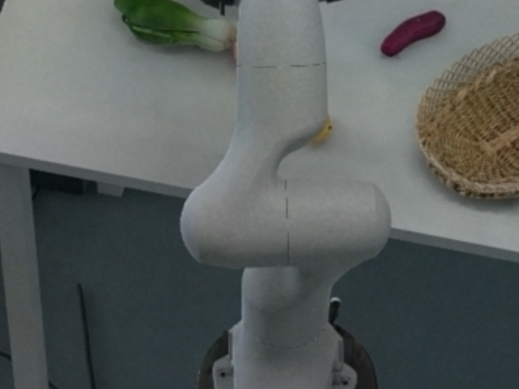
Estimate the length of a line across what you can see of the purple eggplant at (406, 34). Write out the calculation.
Physical span ≈ 10.8 cm
Endpoints: (380, 48), (444, 15)
Apparent span = √((444 − 380)² + (48 − 15)²) = 72 px
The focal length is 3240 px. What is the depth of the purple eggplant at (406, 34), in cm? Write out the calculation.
Distance = focal length × physical span / apparent span = 3240 × 10.8 / 72 = 486.0 cm
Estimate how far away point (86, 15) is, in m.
4.62
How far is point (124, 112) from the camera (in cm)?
451.1
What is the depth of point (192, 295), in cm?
525.0
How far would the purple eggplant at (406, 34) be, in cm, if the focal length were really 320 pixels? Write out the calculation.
Distance = focal length × physical span / apparent span = 320 × 10.8 / 72 = 48.0 cm
